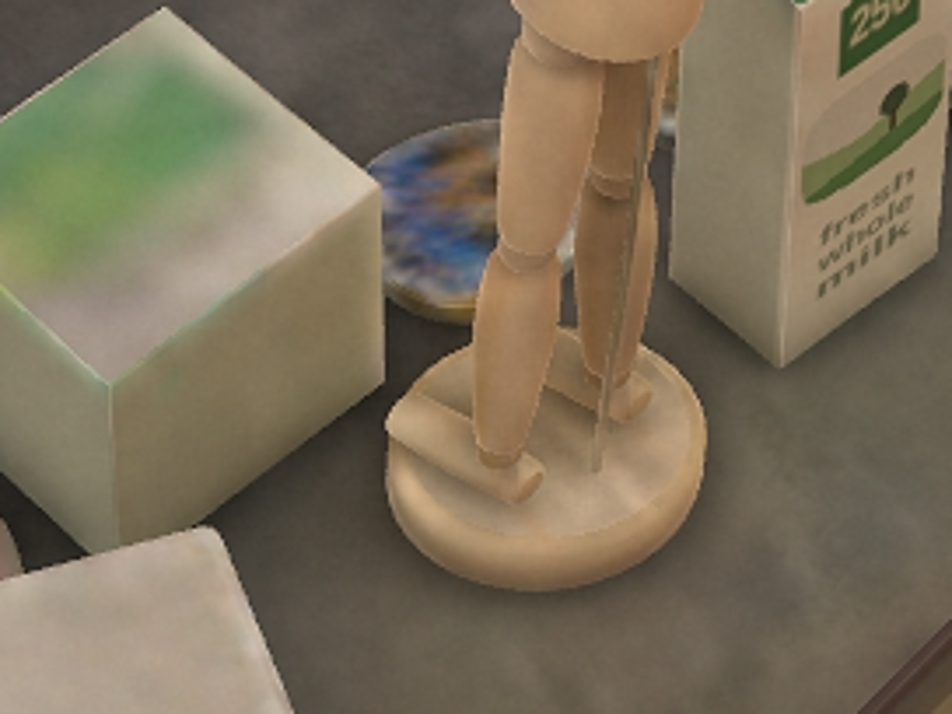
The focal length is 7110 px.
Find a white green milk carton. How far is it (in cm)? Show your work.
Position in the image: (855, 5)
Edges: (679, 74), (947, 96)
Size in pixels = √((947 - 679)² + (96 - 74)²) = 269 px
Actual size ≈ 6.5 cm
Depth = focal length · actual size / size in pixels = 7110 · 6.5 / 269 = 171.8 cm
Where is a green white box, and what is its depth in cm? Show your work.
Position in the image: (176, 327)
Edges: (13, 112), (277, 461)
Size in pixels = √((277 - 13)² + (461 - 112)²) = 438 px
Actual size ≈ 10.2 cm
Depth = focal length · actual size / size in pixels = 7110 · 10.2 / 438 = 165.6 cm
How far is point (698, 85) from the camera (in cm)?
161.5
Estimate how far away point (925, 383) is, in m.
1.660
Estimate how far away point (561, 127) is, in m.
1.506
